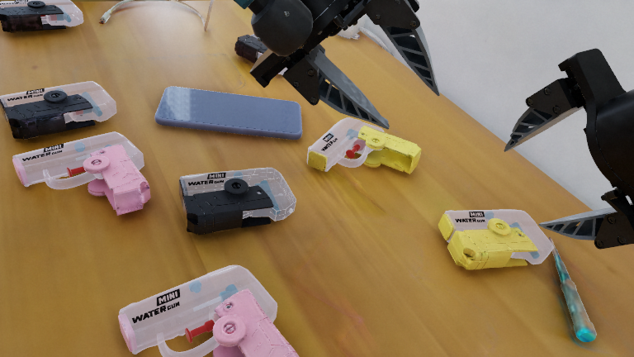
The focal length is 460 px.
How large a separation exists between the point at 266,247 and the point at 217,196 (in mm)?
59

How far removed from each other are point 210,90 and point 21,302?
32.6cm

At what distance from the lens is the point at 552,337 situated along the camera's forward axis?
366 millimetres

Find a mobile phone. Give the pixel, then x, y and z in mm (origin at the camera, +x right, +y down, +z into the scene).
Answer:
(223, 118), at (-103, -66, 504)

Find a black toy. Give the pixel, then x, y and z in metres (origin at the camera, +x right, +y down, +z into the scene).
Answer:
(212,210), at (-0.085, 0.026, 0.371)

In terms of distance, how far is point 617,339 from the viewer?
0.376 m

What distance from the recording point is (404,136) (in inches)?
22.08

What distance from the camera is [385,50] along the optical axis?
75.9cm

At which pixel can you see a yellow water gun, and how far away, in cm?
(503, 245), 40.1 cm

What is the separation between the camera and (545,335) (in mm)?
366

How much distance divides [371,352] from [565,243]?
0.255m

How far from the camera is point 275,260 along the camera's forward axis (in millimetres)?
376

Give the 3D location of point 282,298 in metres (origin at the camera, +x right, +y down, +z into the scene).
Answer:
(-0.026, 0.091, 0.349)

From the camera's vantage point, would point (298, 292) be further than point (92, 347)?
Yes

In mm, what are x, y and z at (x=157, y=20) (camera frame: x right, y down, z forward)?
(-241, -239, 692)

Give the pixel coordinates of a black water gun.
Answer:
(57, 111)

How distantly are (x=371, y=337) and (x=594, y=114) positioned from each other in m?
0.216

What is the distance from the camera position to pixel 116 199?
0.363 m

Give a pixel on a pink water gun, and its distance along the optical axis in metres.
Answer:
[228,296], 0.316 metres

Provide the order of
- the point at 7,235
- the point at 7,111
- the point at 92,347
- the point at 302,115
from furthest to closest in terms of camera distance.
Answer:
the point at 302,115 > the point at 7,111 > the point at 7,235 > the point at 92,347

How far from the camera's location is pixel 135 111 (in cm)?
50.1

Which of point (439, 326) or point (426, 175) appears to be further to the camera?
point (426, 175)
